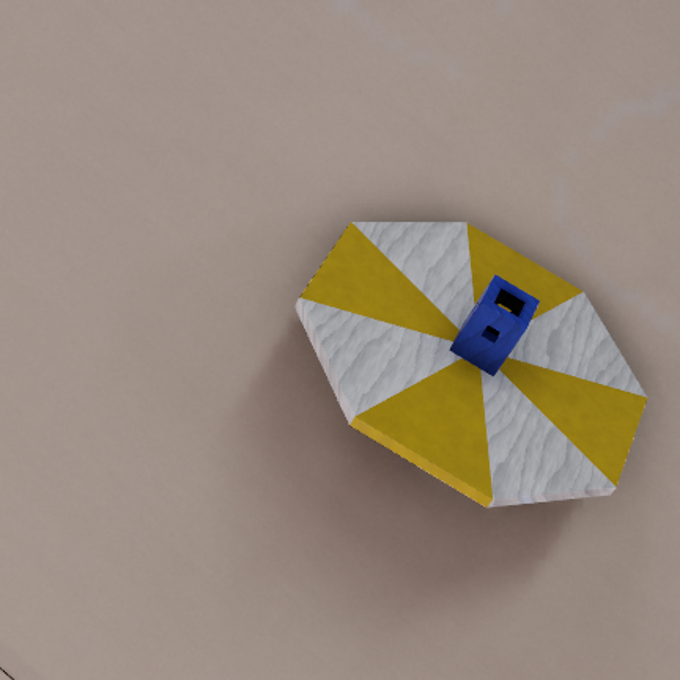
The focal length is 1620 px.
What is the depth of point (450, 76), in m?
0.523
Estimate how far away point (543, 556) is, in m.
0.501
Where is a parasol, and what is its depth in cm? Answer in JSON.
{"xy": [408, 347], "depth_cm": 46.2}
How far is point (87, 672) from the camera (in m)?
0.491
